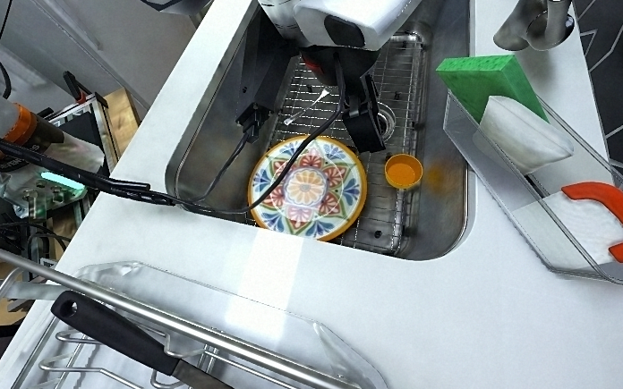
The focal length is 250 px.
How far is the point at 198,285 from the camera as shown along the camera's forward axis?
0.950 feet

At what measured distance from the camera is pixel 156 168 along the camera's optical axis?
0.367 metres

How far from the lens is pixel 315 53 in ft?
0.706

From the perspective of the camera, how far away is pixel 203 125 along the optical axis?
0.425 m

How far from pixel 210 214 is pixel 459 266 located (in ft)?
1.236

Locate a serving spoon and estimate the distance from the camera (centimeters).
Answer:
[94,324], 22.0 centimeters

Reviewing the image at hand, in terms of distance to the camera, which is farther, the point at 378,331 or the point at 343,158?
the point at 343,158

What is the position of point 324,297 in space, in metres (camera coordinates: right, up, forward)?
(0.014, -0.111, 0.271)

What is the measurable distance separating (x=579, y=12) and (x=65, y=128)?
1095mm

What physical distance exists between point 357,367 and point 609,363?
0.216 meters

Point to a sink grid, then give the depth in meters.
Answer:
(405,42), 0.700 meters

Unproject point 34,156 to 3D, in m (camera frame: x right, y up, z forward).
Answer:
(-0.287, 0.039, 0.248)

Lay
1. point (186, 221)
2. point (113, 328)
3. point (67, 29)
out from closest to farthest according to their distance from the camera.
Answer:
point (113, 328) < point (186, 221) < point (67, 29)

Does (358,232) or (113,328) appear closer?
(113,328)

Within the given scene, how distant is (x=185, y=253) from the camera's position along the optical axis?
310 millimetres

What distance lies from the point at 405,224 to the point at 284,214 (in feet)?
0.839

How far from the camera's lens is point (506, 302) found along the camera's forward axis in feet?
0.821

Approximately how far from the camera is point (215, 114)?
0.449 m

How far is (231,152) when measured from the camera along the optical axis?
511 millimetres
